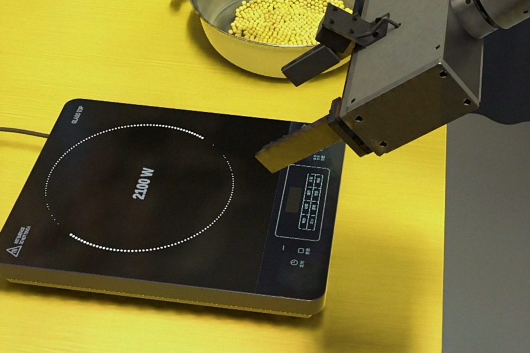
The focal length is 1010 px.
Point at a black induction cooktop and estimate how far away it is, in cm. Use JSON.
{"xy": [99, 178], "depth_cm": 114.8}
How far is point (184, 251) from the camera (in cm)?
106.4
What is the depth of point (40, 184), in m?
1.135
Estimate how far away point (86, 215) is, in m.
1.100
